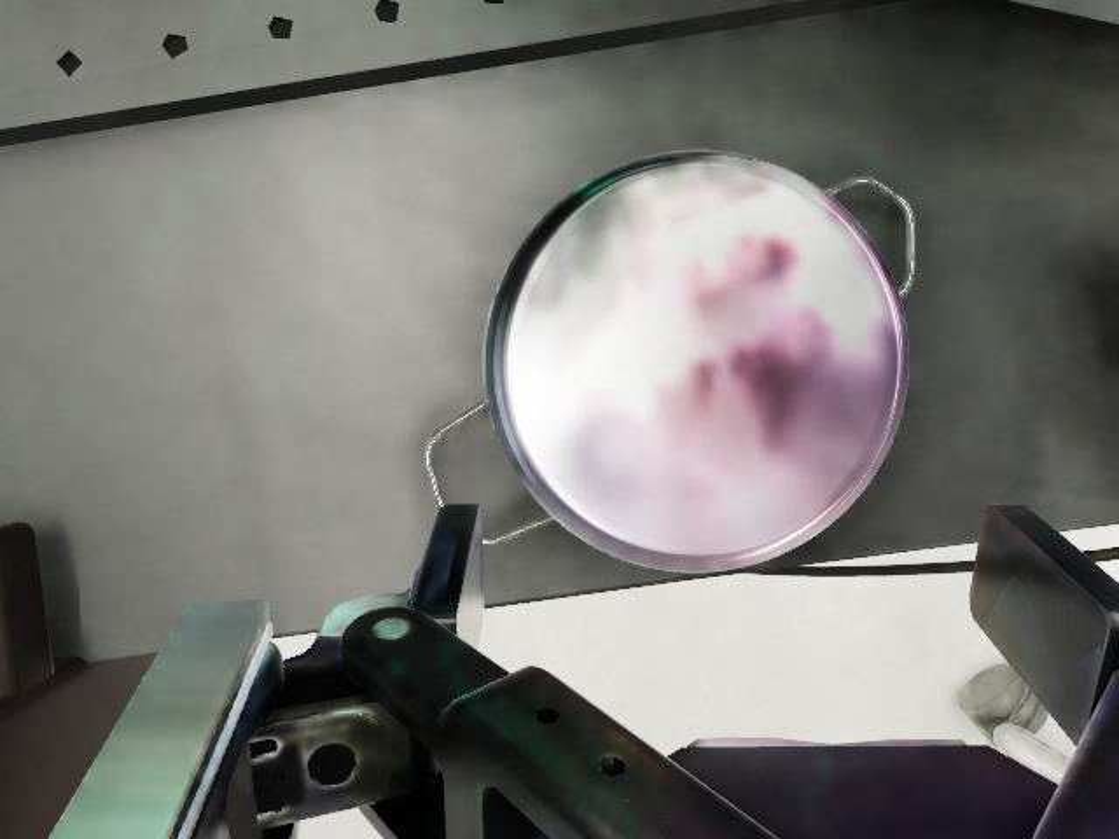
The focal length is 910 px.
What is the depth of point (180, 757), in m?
0.083
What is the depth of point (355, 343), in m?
0.230
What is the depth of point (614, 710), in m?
0.941
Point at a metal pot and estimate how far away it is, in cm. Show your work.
Location: (743, 415)
Opposite edges: (484, 332), (907, 389)
Size in pixels = sqrt((907 - 484)^2 + (389 - 332)^2) = 427 px
True size: about 8.4 cm
Distance from the camera = focal length * true size / size in pixels = 910 * 8.4 / 427 = 17.9 cm
